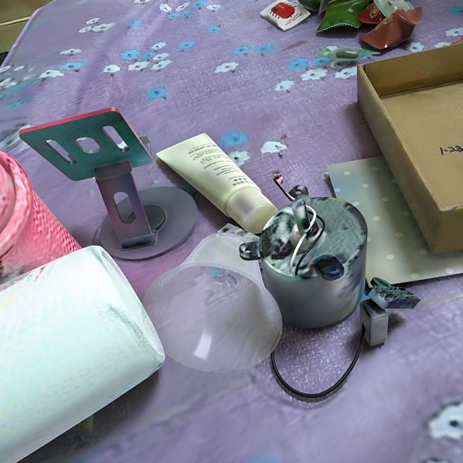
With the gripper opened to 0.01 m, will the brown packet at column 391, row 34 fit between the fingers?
No.
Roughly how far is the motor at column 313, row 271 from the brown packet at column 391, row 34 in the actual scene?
Approx. 0.355 m.
